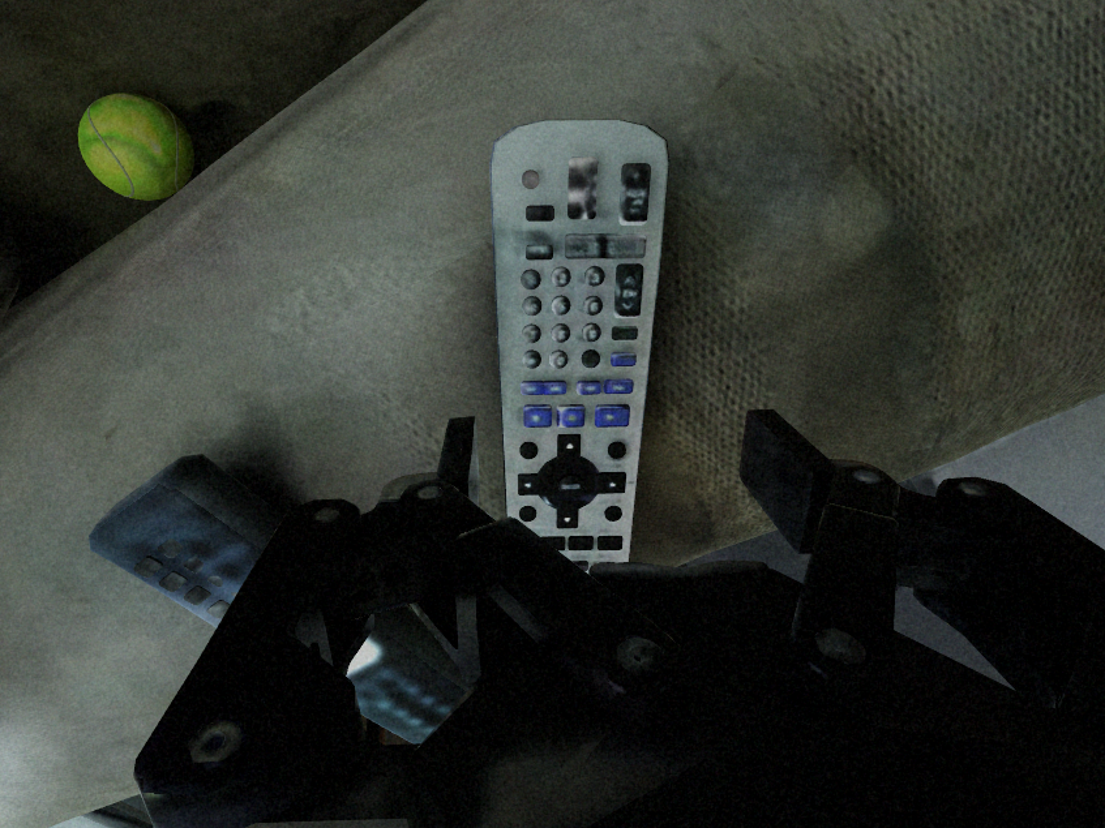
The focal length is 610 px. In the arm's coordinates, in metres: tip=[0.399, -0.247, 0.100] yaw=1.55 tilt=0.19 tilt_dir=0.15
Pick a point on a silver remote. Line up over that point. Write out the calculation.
Silver remote: at (562, 309)
Where the gripper would land: (591, 388)
Error right in the image ≈ -0.010 m
Error up in the image ≈ 0.026 m
Image right, in the arm's axes = (cos(yaw), sin(yaw)) = (cos(1.55), sin(1.55)) = (0.021, 1.000)
Image up, in the arm's axes = (-sin(yaw), cos(yaw)) = (-1.000, 0.021)
Move = error right × image right + error up × image up = -0.010 × (0.021, 1.000) + 0.026 × (-1.000, 0.021) = (-0.026, -0.009) m
Goal = tip + move = (0.399, -0.247) + (-0.026, -0.009) = (0.373, -0.256) m
Length of the move = √((-0.026)² + (-0.009)²) = 0.028 m
Lined up to begin with (within 0.02 m)? 0.028 ≥ 0.02, so no
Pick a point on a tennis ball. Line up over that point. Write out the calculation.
Tennis ball: at (111, 125)
Where the gripper would land: (591, 388)
Error right in the image ≈ -0.246 m
Error up in the image ≈ 0.044 m
Image right, in the arm's axes = (cos(yaw), sin(yaw)) = (cos(1.55), sin(1.55)) = (0.021, 1.000)
Image up, in the arm's axes = (-sin(yaw), cos(yaw)) = (-1.000, 0.021)
Move = error right × image right + error up × image up = -0.246 × (0.021, 1.000) + 0.044 × (-1.000, 0.021) = (-0.049, -0.245) m
Goal = tip + move = (0.399, -0.247) + (-0.049, -0.245) = (0.350, -0.492) m
Length of the move = √((-0.049)² + (-0.245)²) = 0.250 m
Lined up to begin with (within 0.02 m)? 0.250 ≥ 0.02, so no
